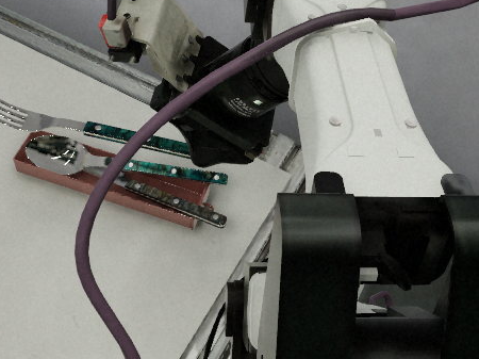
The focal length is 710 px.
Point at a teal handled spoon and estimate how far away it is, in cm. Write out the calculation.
Pixel: (70, 161)
Opposite edges: (27, 143), (94, 166)
Span in pixels = sqrt((94 - 27)^2 + (166 - 143)^2) = 71 px
Actual span ≈ 7.3 cm
Depth = focal length * actual span / span in pixels = 710 * 7.3 / 71 = 73.0 cm
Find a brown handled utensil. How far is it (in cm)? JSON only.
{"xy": [159, 195], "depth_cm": 73.9}
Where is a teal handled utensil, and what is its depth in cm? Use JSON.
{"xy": [36, 118], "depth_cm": 66.3}
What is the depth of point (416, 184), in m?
0.28
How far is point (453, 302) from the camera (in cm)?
26.5
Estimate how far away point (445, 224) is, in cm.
28.1
